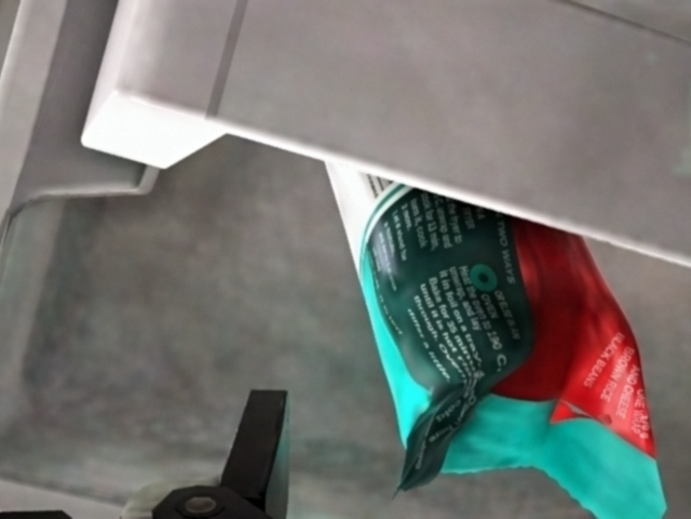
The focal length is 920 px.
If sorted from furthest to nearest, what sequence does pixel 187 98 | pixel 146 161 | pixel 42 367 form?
pixel 42 367, pixel 146 161, pixel 187 98

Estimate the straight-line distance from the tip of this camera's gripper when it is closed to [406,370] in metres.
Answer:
0.044

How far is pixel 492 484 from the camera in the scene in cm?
31.3

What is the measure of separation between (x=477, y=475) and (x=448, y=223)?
0.469 ft

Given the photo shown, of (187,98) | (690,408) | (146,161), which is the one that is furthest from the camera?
(690,408)

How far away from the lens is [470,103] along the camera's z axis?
0.182 metres

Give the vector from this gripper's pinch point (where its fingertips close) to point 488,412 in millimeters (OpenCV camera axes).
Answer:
(-3, 3, 27)

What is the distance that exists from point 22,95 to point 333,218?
0.358 ft

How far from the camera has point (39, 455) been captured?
0.815 ft

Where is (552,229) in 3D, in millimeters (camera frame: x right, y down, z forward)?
(45, -7, 203)

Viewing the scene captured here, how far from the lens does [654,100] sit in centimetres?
18.8

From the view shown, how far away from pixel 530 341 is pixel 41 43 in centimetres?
13.7

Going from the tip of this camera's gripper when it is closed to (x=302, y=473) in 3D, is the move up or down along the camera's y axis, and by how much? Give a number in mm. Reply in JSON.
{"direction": "down", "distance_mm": 39}

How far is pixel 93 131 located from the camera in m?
0.210

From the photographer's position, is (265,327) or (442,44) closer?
(442,44)

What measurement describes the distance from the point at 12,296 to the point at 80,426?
55 millimetres

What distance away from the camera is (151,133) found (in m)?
0.196

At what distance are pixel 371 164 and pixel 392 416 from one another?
0.146 m

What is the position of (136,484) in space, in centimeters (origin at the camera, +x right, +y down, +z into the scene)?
(-5.6, 6.0, 24.8)

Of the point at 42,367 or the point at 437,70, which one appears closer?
the point at 437,70

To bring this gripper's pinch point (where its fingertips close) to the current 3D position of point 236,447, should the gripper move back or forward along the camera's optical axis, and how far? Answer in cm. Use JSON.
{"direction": "back", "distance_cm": 3.7}

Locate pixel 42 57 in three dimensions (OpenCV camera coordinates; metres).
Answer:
(-0.074, -0.049, 0.226)

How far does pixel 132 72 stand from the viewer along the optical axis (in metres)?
0.173

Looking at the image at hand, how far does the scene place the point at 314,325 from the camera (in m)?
0.301

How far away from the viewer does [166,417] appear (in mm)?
294

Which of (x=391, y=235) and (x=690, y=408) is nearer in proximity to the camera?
(x=391, y=235)

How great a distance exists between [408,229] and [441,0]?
0.160 feet
